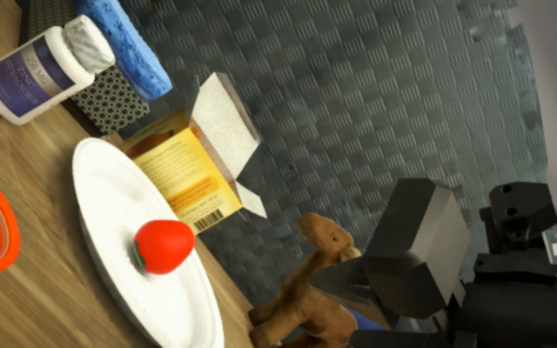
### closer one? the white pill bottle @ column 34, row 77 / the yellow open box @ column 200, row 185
The white pill bottle.

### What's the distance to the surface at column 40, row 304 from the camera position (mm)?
About 334 mm.

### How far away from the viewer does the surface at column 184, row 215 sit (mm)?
About 627 mm.

